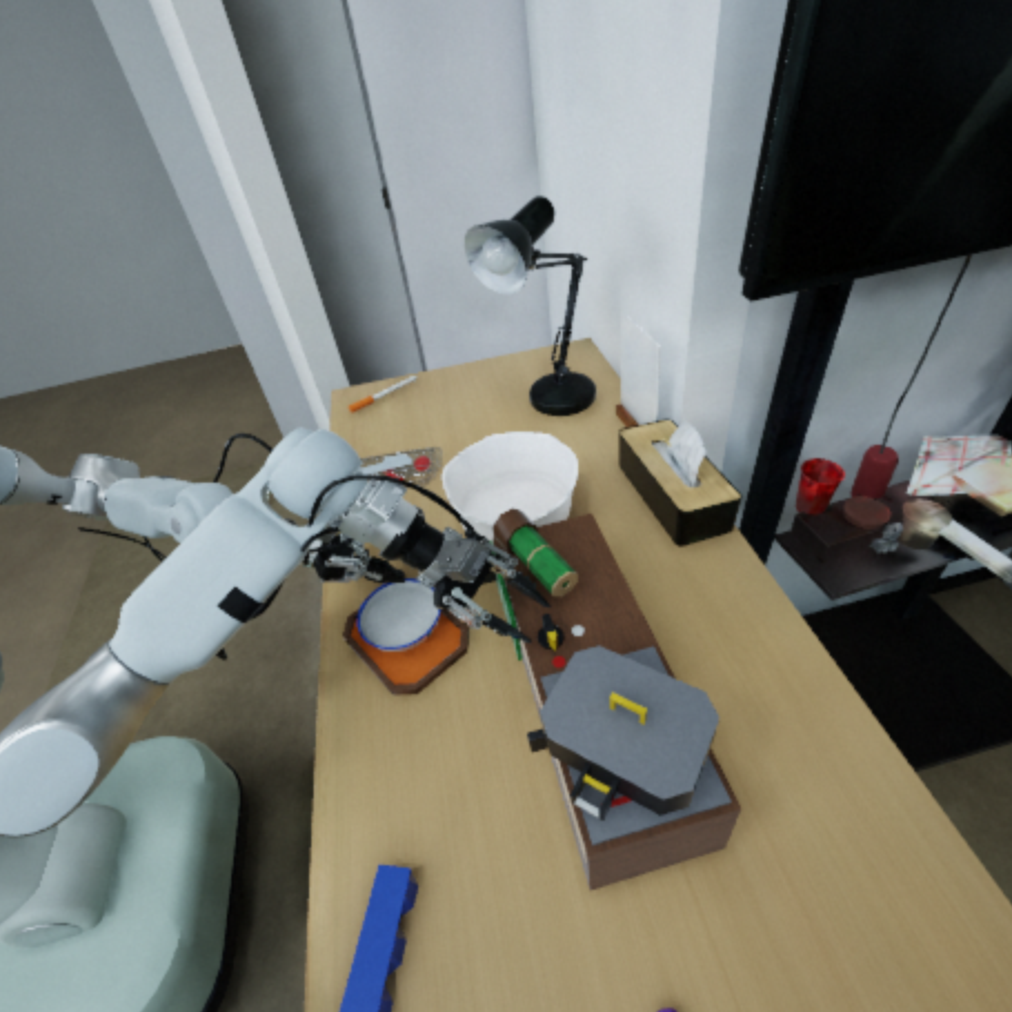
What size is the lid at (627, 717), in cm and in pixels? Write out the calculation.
Real size: about 15.2 cm
Endpoints: (558, 683), (704, 756)
Size in pixels = sqrt((704 - 558)^2 + (756 - 683)^2) = 163 px
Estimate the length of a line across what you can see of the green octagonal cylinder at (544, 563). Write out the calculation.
Real size: about 10.5 cm
Endpoints: (516, 533), (571, 591)
Size in pixels = sqrt((571 - 516)^2 + (591 - 533)^2) = 80 px
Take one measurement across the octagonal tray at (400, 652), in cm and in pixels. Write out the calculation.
Real size: about 16.1 cm
Endpoints: (356, 652), (467, 652)
Size in pixels = 467 - 356 = 111 px
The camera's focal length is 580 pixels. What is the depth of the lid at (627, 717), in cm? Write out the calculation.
Distance = focal length * real size / size in pixels = 580 * 15.2 / 163 = 54.1 cm
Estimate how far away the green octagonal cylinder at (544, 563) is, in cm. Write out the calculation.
Distance = focal length * real size / size in pixels = 580 * 10.5 / 80 = 76.1 cm
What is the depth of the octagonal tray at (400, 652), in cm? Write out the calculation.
Distance = focal length * real size / size in pixels = 580 * 16.1 / 111 = 84.1 cm
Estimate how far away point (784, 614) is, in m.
0.814
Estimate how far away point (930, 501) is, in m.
1.079
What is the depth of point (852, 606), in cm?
156.2
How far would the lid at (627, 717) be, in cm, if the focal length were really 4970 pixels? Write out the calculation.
Distance = focal length * real size / size in pixels = 4970 * 15.2 / 163 = 463.5 cm
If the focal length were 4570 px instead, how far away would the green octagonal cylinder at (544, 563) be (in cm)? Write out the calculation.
Distance = focal length * real size / size in pixels = 4570 * 10.5 / 80 = 599.8 cm
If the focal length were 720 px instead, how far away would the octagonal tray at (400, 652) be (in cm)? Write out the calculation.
Distance = focal length * real size / size in pixels = 720 * 16.1 / 111 = 104.4 cm
